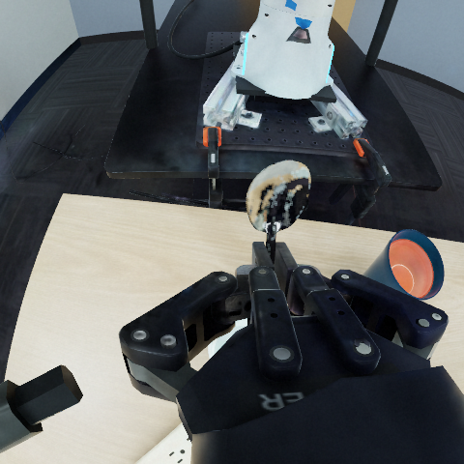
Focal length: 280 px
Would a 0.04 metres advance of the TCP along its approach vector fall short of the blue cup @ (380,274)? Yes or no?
yes
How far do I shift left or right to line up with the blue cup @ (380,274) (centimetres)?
15.0 to the right
